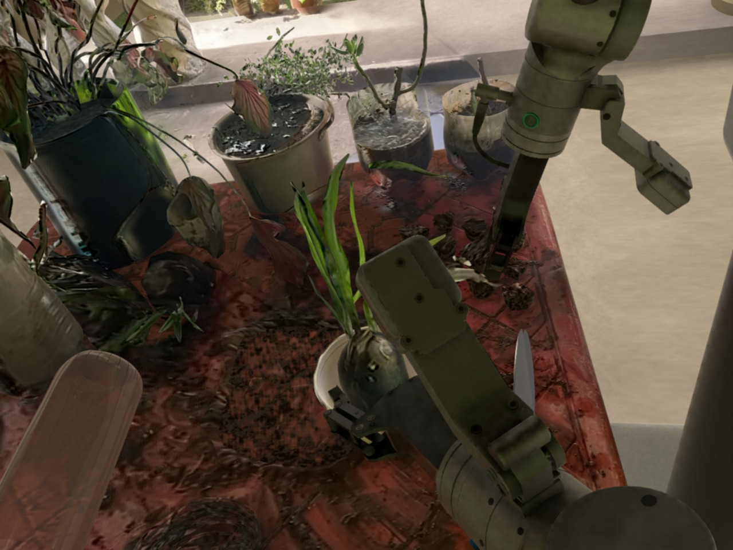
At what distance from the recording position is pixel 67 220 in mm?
788

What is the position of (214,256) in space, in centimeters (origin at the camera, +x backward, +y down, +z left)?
(-77.1, -2.3, 19.2)

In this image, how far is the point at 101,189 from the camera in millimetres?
768

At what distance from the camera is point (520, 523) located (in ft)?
0.868

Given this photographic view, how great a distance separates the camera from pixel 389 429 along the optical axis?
0.383 meters

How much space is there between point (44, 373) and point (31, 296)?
9.0cm

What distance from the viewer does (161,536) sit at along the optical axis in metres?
0.498

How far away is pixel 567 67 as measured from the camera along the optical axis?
0.462 m

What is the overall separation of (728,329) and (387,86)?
524 mm

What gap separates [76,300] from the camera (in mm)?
768

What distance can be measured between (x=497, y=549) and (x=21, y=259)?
1.902ft

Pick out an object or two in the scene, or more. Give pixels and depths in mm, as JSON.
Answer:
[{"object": "black plastic pot", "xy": [76, 159], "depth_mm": 733}, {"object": "beige pot", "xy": [229, 138], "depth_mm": 852}, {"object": "seedling", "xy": [363, 353], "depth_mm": 515}, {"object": "cut plastic bottle planter", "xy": [400, 130], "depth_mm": 781}, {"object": "clear plastic container", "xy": [90, 420], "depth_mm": 568}]

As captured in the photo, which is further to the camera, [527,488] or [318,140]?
[318,140]

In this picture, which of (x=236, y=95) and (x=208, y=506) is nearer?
(x=208, y=506)

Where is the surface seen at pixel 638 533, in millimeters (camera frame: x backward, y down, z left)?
(-219, 93, -97)

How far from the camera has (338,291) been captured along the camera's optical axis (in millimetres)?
510

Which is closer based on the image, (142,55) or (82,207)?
(82,207)

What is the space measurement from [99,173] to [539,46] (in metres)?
0.547
